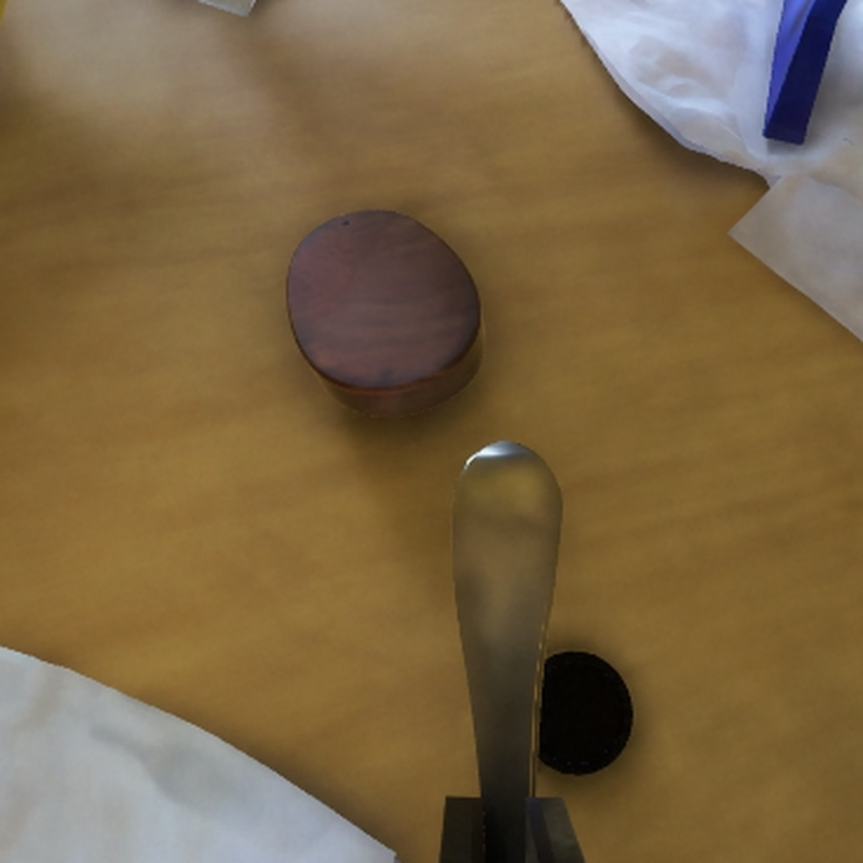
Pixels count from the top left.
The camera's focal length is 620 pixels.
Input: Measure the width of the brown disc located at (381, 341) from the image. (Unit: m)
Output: Around 0.054 meters, I'd say.
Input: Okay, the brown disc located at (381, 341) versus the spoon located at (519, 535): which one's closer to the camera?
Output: The spoon is closest.
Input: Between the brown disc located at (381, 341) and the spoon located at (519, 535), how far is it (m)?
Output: Straight line: 0.071 meters.
